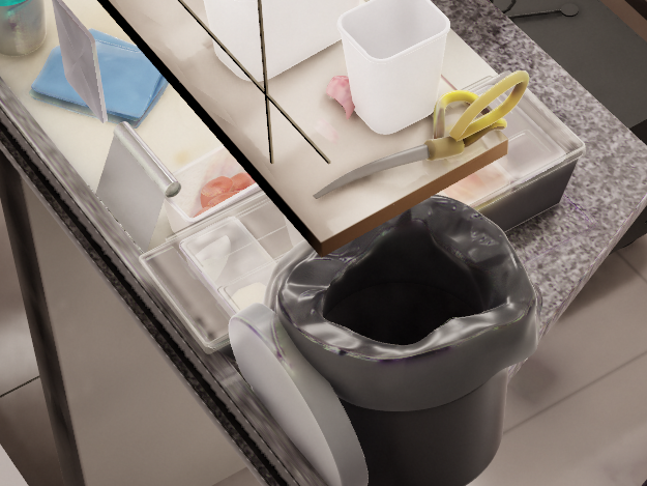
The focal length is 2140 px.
Query: The grey bin lid at x=344, y=467 vs the spot at x=623, y=374: is the first one farther from the camera? Return a boolean.
Result: false
Query: Is the scissors at x=450, y=145 or the shaker jar at x=29, y=29 the nearer one?
Result: the scissors
Query: Check: the small white pot at x=377, y=48 nearer than 1 m to camera? Return a boolean.
Result: false
Query: Measure the straight-line distance from the scissors at x=450, y=145 to the small white pot at x=377, y=48. Roughly is fine.
Result: about 0.1 m
Query: what depth is the spot at x=226, y=50 at
Roughly is fine.
Result: about 1.8 m
Query: How far from the camera would you say the spot at x=606, y=39 is? Roughly is fine.
Result: about 3.4 m
